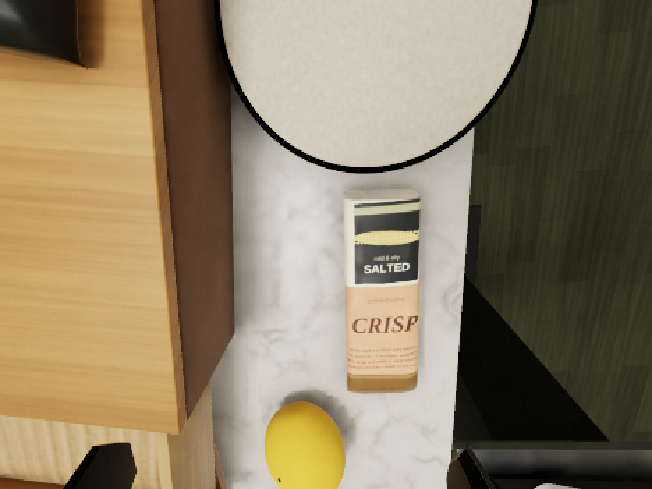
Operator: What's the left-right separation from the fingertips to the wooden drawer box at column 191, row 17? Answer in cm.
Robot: 6.1 centimetres to the left
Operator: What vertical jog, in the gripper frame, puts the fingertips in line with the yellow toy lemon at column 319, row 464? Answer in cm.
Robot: 20.2 centimetres down
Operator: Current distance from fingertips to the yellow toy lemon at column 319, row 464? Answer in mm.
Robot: 254 millimetres
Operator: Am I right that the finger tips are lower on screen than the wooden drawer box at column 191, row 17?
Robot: yes
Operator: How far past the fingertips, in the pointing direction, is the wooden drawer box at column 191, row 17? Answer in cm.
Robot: 14.8 centimetres
